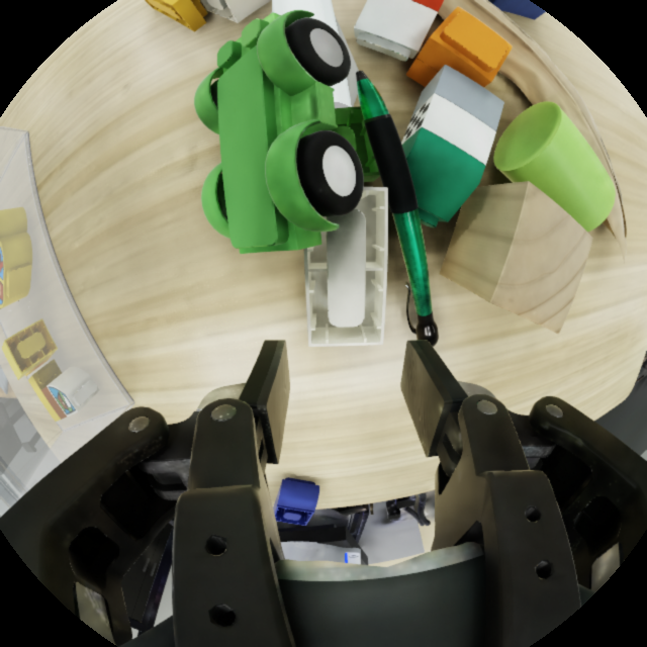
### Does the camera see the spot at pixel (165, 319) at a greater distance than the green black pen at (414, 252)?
yes

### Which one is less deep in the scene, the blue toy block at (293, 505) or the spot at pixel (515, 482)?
The spot at pixel (515, 482) is closer.

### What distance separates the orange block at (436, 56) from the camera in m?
Close to 0.064 m.

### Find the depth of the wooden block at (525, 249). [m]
0.076 m or so.

